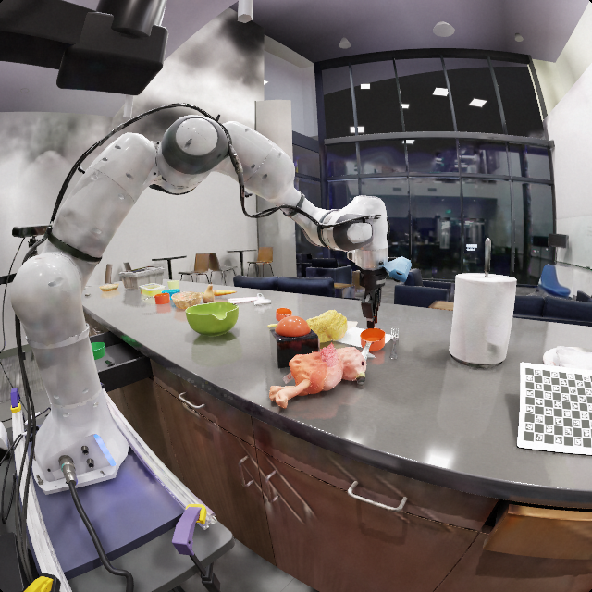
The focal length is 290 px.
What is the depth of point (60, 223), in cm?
34.4
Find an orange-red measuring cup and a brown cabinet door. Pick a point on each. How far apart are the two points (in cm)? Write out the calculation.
Orange-red measuring cup: pixel (371, 343), depth ~ 75.0 cm
Brown cabinet door: pixel (208, 455), depth ~ 77.3 cm
Gap in the image plane ~ 60.2 cm
Depth gap = 77.3 - 75.0 = 2.3 cm
Straight-line distance = sqrt(gap in the image plane**2 + depth gap**2) = sqrt(60.2**2 + 2.3**2) = 60.2 cm
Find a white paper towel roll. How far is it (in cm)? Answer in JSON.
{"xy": [485, 305], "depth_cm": 57.0}
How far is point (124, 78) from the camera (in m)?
0.088
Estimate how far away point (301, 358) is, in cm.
57.7
